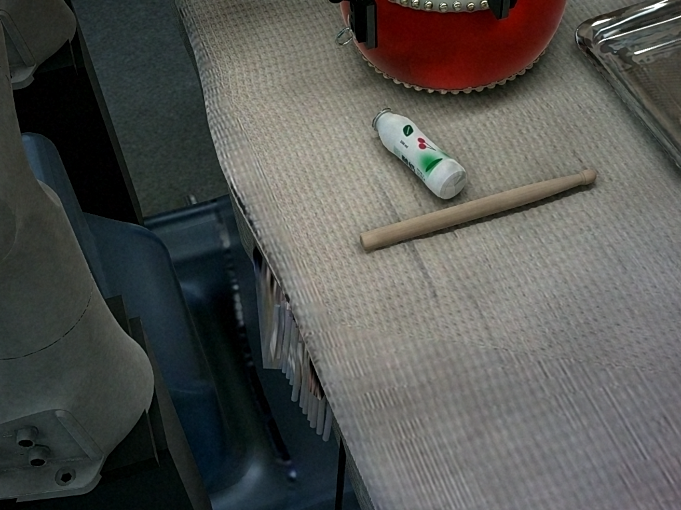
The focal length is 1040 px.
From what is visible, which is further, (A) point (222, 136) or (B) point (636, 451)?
(A) point (222, 136)

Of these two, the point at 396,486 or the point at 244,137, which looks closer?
the point at 396,486

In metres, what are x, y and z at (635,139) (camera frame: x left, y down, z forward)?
(-0.291, -0.114, 1.028)

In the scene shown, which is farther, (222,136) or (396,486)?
(222,136)

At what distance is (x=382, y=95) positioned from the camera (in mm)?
1093

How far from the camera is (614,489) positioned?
800 millimetres

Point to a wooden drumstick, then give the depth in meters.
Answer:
[538,190], 0.974 meters

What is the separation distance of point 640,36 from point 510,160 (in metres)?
0.233

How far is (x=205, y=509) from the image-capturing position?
1.099 m

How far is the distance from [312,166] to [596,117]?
11.43 inches

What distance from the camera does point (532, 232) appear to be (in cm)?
96.4

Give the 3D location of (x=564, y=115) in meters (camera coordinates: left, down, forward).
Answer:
(-0.227, -0.142, 1.056)

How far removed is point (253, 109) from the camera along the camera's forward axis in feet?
3.575

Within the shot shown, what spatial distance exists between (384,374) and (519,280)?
155 millimetres

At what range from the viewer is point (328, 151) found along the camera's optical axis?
3.425ft

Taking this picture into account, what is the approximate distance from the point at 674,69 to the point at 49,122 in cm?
69.4

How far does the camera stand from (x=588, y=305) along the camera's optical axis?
909mm

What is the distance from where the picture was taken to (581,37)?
1101 mm
